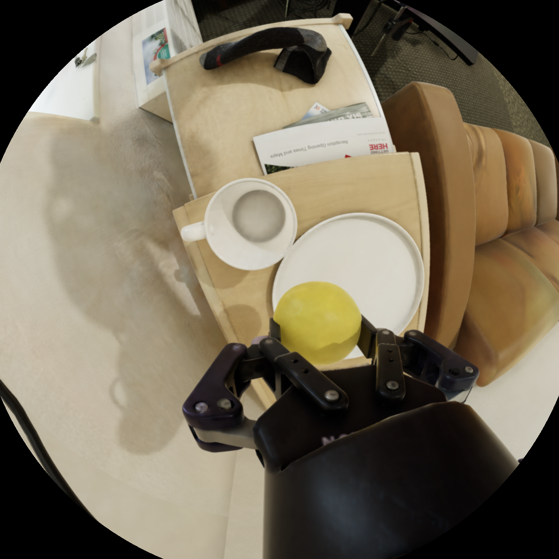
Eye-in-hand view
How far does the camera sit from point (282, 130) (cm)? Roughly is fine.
The distance from the camera to point (282, 130) is 26 cm.
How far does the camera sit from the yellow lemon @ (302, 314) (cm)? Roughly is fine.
The distance from the camera to the yellow lemon @ (302, 314) is 13 cm.
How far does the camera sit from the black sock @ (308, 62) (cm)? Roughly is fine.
The distance from the camera to the black sock @ (308, 62) is 20 cm.
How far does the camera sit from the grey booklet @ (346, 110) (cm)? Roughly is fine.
The distance from the camera to the grey booklet @ (346, 110) is 24 cm.
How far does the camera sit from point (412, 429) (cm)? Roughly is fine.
The distance from the camera to point (412, 429) is 3 cm.
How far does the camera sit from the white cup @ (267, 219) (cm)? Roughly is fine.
The distance from the camera to the white cup @ (267, 219) is 28 cm.
